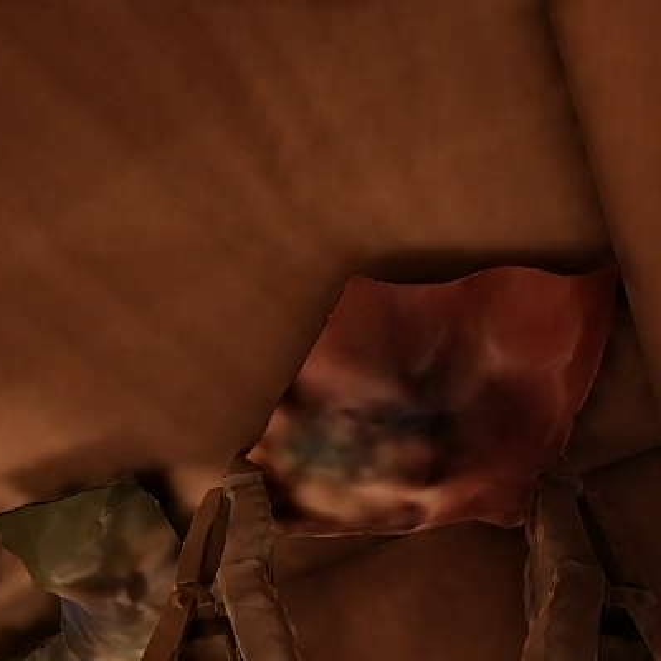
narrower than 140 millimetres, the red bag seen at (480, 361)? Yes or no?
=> yes
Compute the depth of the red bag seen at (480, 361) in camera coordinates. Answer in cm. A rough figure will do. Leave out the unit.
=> 10
